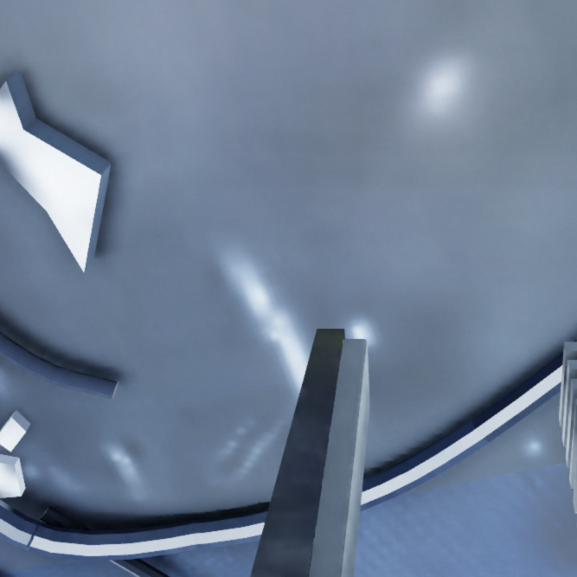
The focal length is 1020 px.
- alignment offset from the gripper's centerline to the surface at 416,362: 0.008 metres to the left / 0.050 metres down.
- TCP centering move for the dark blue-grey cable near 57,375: 0.085 metres to the left / 0.050 metres down.
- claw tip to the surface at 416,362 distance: 0.091 metres.
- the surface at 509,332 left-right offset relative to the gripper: 0.012 metres to the right.
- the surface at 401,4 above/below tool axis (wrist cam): 0.029 metres up.
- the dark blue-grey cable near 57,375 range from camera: 0.219 metres.
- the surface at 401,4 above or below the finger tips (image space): Above.
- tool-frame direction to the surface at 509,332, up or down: Down.
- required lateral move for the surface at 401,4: Left.
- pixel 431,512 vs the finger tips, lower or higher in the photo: Lower.
